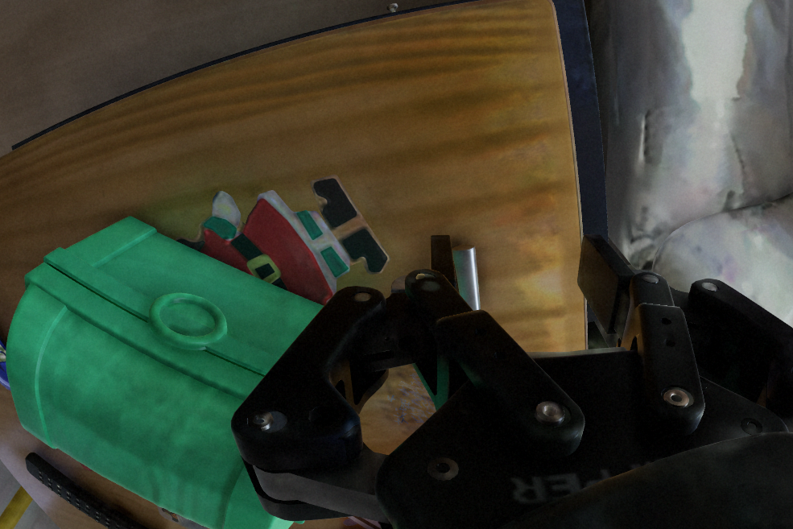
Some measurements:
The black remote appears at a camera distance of 277 millimetres.
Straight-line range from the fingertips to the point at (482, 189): 32 millimetres.
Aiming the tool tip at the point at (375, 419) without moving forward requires 63 millimetres to the left and 110 millimetres down.
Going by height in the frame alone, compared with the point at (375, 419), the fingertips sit higher.
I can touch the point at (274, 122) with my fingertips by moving 96 millimetres to the left, 49 millimetres up and 23 millimetres forward.
